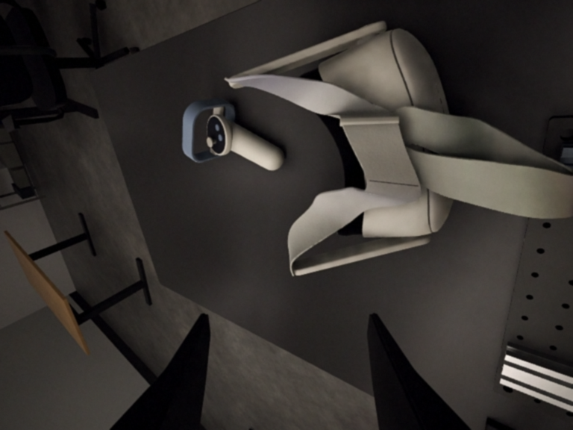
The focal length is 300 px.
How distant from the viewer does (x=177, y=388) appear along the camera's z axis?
0.092 metres

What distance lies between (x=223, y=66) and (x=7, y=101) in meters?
1.612

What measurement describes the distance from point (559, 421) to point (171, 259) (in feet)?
2.468

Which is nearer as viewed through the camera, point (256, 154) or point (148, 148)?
point (256, 154)

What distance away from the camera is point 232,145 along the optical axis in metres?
0.417

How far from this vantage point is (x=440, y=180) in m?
0.225

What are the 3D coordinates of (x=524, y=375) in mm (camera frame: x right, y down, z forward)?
(232, 156, 294)

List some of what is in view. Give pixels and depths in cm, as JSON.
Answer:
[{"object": "headset", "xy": [435, 160], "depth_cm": 22.0}, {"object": "hand controller", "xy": [218, 126], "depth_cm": 40.9}]

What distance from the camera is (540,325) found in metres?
0.287

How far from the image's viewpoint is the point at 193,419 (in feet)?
0.347

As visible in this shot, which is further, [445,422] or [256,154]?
[256,154]

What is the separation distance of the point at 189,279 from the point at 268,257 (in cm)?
32.9

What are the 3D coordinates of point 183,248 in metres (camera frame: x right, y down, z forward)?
(-0.242, 0.078, 0.711)

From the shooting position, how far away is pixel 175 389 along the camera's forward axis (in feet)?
0.298

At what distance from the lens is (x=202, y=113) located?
1.603 feet

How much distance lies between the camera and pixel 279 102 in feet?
1.277

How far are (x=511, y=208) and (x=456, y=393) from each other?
0.303m
